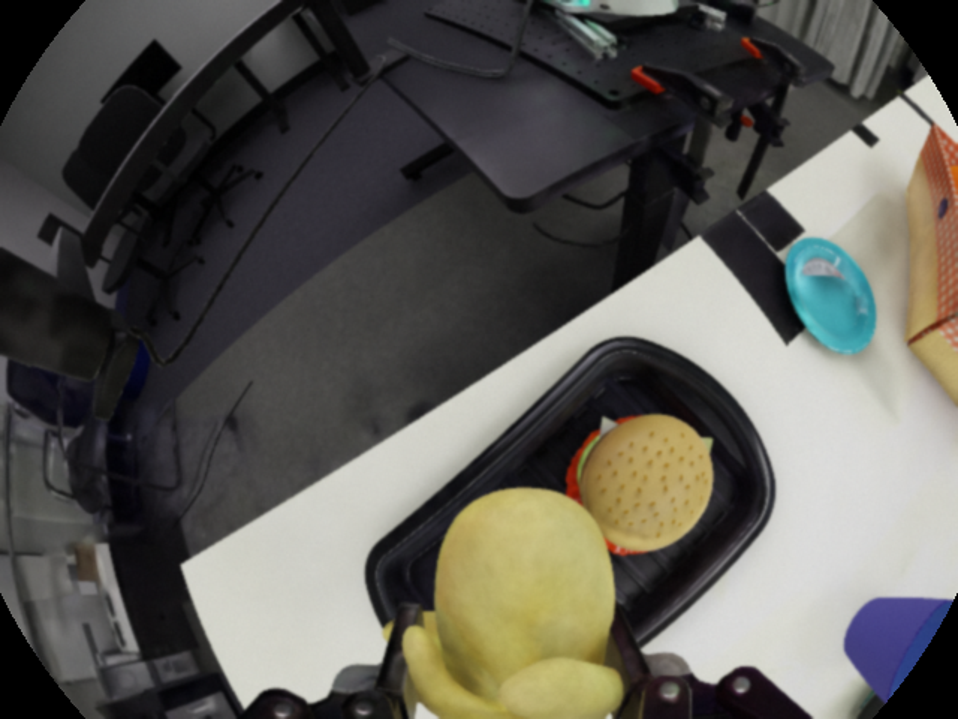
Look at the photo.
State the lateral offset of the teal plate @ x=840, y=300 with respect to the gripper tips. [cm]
right: 27.4 cm

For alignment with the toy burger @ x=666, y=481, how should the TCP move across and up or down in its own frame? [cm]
right: 7.3 cm; up: 2.8 cm

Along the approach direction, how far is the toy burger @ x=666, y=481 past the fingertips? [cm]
~4.2 cm

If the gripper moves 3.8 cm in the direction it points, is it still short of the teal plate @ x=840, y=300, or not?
yes

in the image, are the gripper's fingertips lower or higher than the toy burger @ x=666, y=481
lower

